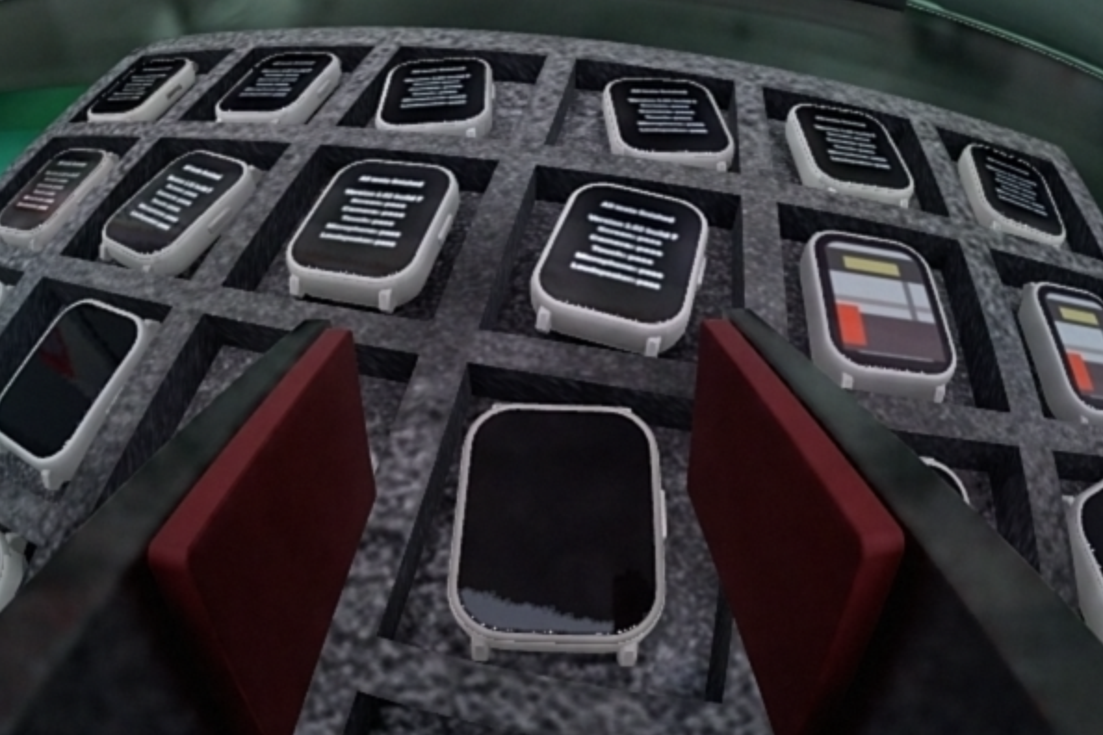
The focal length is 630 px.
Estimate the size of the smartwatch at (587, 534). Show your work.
Physical size ~ 3.8 cm
Endpoints: (453, 529), (666, 538)
Apparent size = sqrt((666 - 453)**2 + (538 - 529)**2) = 213 px
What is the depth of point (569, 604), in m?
0.098
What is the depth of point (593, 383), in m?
0.126
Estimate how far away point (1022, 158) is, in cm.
18.8
